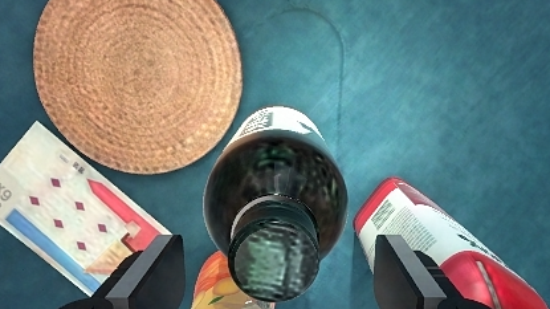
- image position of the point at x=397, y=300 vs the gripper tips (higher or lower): lower
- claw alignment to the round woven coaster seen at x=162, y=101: left: 0.09 m, then up: 0.04 m
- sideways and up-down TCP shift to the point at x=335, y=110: right: 0.04 m, then up: 0.03 m
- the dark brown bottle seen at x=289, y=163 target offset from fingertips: right: 0.00 m, then up: 0.03 m, then forward: 0.03 m
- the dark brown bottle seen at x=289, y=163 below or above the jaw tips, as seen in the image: above
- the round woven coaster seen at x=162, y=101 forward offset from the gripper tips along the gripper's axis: 0.18 m
